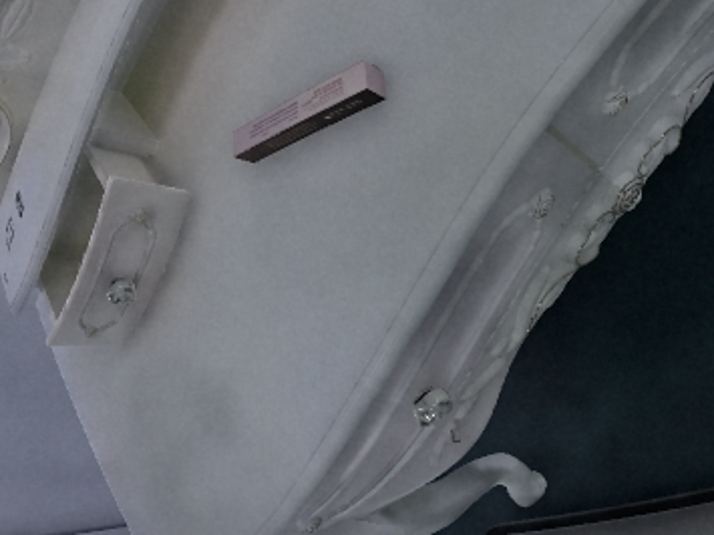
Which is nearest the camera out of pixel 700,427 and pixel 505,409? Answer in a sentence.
Out of pixel 700,427 and pixel 505,409, closest to the camera is pixel 700,427.

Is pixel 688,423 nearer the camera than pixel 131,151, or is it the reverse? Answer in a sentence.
In this photo, of pixel 688,423 and pixel 131,151, the one closer to the camera is pixel 131,151.

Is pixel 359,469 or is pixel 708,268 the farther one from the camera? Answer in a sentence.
Checking pixel 359,469 against pixel 708,268, the farther from the camera turns out to be pixel 708,268.

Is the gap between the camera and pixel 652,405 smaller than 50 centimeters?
no

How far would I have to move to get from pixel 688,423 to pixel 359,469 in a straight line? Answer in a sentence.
The direct distance between pixel 688,423 and pixel 359,469 works out to 69.3 centimeters.

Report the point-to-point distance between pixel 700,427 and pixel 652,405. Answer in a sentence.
Pixel 652,405 lies at a distance from pixel 700,427 of about 9.2 centimeters.

